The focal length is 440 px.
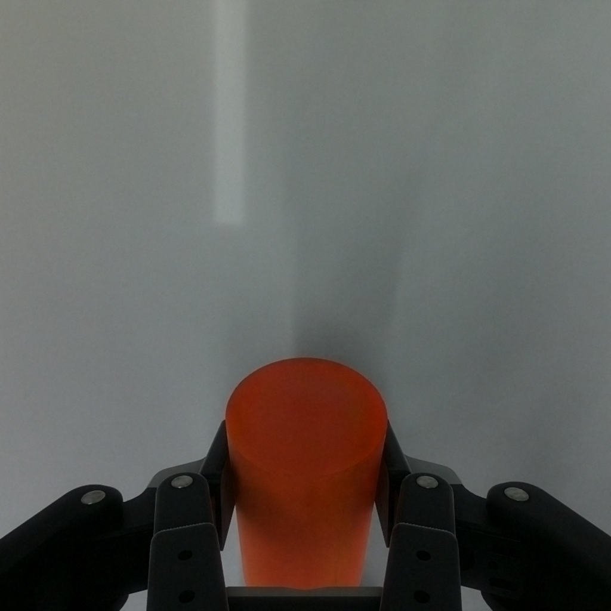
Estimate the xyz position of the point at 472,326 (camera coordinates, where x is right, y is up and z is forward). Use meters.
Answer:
(0.080, -0.010, 0.210)

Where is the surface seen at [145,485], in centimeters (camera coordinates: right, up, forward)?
(-8.7, -9.8, 23.9)

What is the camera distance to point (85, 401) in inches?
8.82

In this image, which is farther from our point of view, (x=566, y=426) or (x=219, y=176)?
(x=566, y=426)

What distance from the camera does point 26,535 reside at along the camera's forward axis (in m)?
0.09

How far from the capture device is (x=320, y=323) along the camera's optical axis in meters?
0.21

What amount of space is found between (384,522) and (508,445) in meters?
0.14

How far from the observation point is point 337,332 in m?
0.21

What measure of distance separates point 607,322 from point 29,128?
0.27 meters

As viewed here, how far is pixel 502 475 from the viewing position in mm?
234

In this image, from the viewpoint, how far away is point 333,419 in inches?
4.74

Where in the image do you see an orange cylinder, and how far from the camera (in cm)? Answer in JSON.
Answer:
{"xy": [308, 484], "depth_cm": 10.6}

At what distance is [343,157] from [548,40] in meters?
0.09

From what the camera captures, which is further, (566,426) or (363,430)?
(566,426)

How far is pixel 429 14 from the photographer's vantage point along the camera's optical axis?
0.17m

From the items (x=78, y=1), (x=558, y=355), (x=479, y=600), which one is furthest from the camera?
(x=479, y=600)

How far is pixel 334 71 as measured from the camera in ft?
0.59

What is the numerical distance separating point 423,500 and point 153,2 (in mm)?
198
